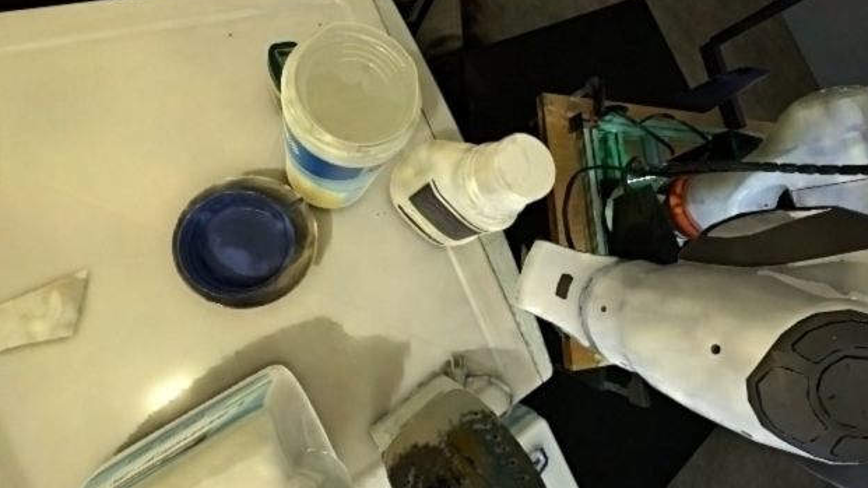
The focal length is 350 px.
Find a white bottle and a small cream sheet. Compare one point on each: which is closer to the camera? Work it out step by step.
White bottle: at (413, 179), depth ~ 39.4 cm
Small cream sheet: at (28, 316), depth ~ 33.2 cm
Comparison: 33.2 < 39.4
Closer: small cream sheet
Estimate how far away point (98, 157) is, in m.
0.380
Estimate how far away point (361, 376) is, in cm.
42.7
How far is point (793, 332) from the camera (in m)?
0.156
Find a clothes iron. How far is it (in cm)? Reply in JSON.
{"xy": [453, 483], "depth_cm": 30.1}
